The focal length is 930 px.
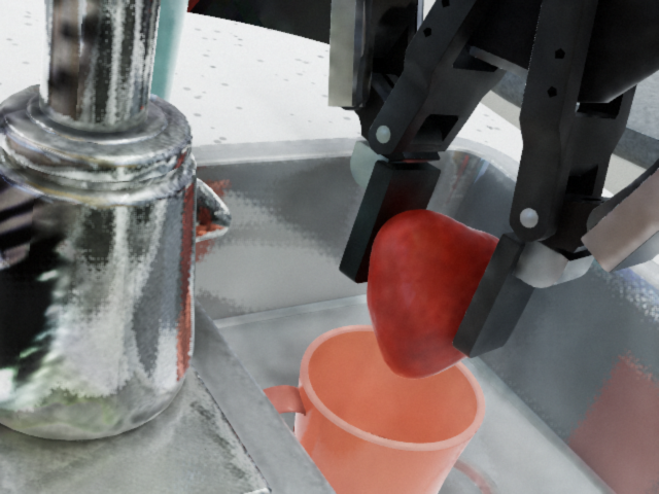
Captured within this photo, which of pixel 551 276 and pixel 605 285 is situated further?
pixel 605 285

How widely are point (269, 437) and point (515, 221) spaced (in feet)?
0.261

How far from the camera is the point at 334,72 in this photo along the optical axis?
26.2 cm

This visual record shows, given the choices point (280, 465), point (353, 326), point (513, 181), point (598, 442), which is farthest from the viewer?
point (513, 181)

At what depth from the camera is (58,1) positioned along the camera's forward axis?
147mm

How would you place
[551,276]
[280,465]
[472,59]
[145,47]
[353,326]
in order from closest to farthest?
1. [145,47]
2. [280,465]
3. [551,276]
4. [472,59]
5. [353,326]

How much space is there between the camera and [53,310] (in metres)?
0.161

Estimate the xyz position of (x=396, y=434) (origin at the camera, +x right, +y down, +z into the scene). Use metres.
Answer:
(0.023, 0.065, 0.318)

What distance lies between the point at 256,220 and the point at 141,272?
0.600 feet

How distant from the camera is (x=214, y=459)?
0.180 meters

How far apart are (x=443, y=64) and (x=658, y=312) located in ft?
0.440

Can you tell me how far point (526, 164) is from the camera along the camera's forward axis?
0.737 feet

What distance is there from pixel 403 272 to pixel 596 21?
0.081 m

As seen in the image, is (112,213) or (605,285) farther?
(605,285)

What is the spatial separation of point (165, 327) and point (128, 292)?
0.52 inches

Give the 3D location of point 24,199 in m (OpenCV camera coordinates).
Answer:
(-0.051, -0.008, 0.154)

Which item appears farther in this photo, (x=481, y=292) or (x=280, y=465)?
(x=481, y=292)

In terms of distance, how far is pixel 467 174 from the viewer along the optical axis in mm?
386

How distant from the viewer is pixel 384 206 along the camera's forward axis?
0.258 meters

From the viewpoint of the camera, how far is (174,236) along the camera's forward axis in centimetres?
16.7

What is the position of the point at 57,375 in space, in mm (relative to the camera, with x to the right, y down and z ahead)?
(-49, 23, 166)

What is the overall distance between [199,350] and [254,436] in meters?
0.032

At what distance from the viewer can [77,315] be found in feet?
0.532
